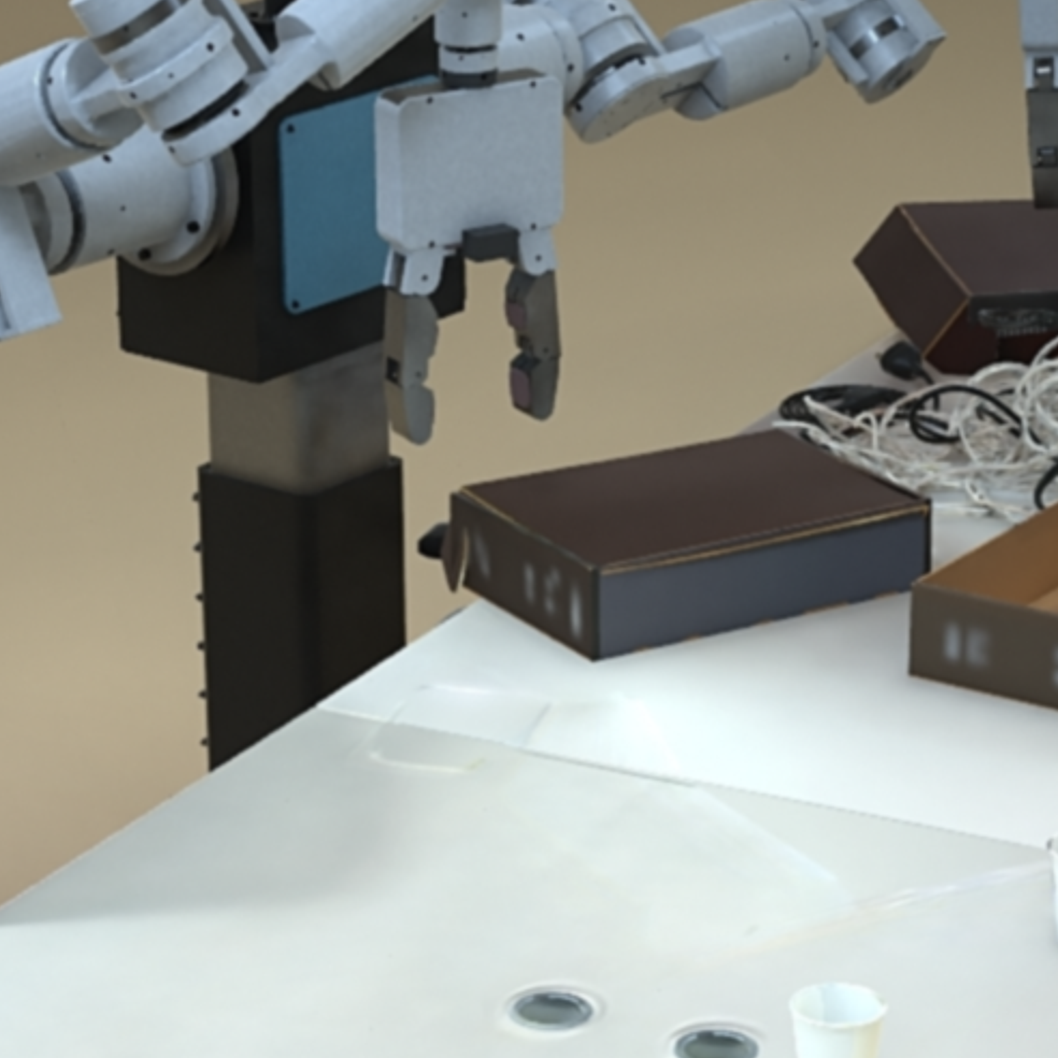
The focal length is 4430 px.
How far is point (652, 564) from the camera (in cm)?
363.3
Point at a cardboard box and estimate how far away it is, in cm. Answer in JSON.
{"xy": [790, 508], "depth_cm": 374.8}
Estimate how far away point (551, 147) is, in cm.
359.7
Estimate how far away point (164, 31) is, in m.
3.286
